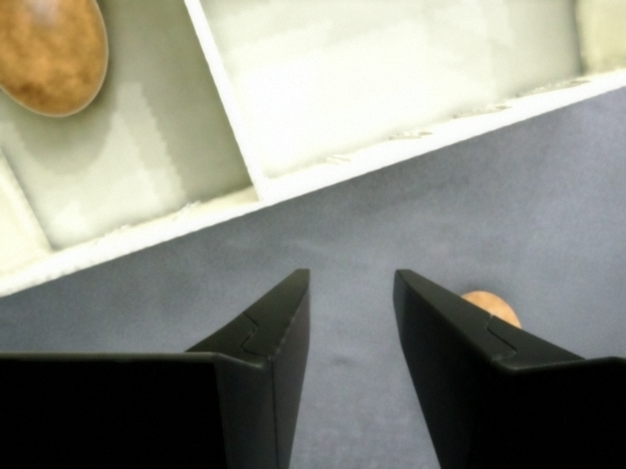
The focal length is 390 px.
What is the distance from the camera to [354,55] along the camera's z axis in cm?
18.5

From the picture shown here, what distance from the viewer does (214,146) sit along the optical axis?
186 millimetres

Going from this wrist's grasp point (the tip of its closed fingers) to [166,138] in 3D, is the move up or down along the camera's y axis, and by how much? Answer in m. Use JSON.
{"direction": "up", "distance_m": 0.060}

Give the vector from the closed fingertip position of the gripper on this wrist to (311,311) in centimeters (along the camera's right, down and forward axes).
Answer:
(-1.2, 2.7, 10.1)

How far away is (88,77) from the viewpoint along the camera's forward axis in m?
0.148

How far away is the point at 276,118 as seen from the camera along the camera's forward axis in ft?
0.612

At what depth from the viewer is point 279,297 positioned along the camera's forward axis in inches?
3.34

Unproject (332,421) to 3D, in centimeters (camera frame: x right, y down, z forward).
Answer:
(1.2, 11.1, 22.9)

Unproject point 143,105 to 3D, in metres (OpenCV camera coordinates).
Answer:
(-0.078, -0.060, 0.178)

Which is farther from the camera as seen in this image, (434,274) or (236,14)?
(434,274)

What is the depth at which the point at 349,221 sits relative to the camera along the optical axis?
0.205 m

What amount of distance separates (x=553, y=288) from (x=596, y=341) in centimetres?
5.1

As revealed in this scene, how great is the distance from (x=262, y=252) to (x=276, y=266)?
1.1cm

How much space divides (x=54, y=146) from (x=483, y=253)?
0.225 meters

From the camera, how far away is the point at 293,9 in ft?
0.582

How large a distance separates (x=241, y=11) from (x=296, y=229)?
0.105 meters

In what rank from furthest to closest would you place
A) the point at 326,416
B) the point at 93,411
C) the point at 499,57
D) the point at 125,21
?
the point at 326,416 → the point at 499,57 → the point at 125,21 → the point at 93,411

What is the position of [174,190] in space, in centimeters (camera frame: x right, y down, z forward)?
(-6.7, -2.2, 18.8)

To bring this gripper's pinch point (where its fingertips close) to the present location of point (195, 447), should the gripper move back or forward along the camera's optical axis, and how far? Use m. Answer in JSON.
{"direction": "back", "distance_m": 0.071}

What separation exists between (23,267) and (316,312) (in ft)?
0.448

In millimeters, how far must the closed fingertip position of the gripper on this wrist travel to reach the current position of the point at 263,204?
40

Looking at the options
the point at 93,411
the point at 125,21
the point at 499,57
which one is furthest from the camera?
the point at 499,57

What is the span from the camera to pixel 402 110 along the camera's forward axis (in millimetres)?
193

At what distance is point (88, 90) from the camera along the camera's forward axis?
152mm

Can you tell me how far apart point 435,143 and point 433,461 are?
0.695 ft

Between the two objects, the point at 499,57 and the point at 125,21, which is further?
the point at 499,57
